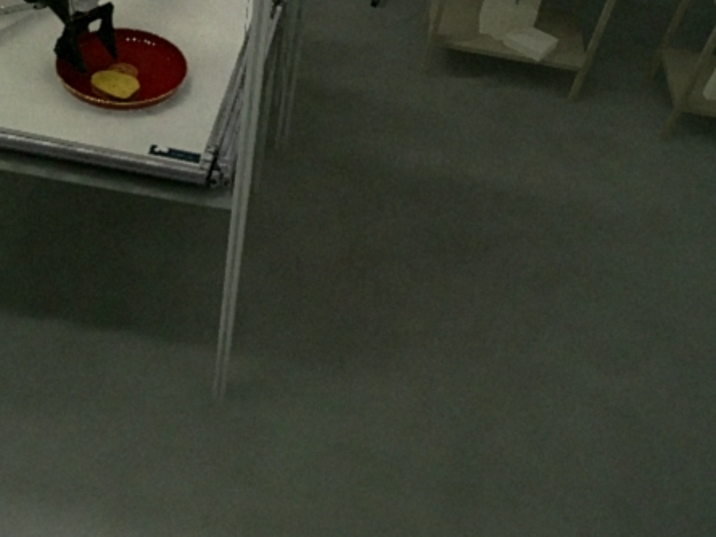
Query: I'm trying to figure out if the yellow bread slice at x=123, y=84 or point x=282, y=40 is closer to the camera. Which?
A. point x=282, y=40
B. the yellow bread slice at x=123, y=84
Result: B. the yellow bread slice at x=123, y=84
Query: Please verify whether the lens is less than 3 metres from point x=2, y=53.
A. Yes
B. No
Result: A. Yes
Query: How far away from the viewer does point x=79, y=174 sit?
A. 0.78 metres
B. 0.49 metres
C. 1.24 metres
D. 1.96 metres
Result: D. 1.96 metres
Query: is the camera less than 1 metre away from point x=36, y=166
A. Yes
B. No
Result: B. No
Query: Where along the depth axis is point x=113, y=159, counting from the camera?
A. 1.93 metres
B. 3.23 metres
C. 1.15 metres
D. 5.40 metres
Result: A. 1.93 metres
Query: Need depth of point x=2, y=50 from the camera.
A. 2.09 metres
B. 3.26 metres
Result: A. 2.09 metres
